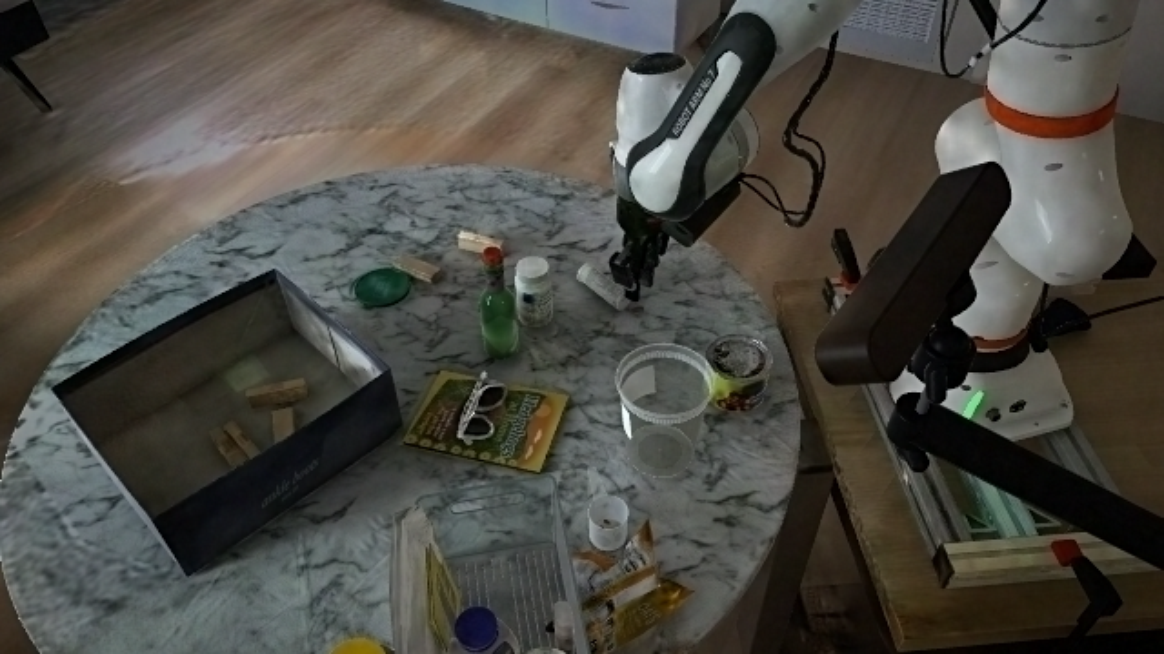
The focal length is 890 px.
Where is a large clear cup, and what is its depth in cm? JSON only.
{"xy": [650, 396], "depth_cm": 112.3}
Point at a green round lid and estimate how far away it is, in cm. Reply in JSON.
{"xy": [397, 282], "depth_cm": 136.0}
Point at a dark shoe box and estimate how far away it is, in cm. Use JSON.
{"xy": [153, 411], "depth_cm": 118.3}
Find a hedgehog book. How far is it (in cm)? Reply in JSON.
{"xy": [441, 413], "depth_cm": 116.6}
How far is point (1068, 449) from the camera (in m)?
1.109
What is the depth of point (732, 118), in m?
0.896
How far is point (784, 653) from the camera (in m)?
1.600
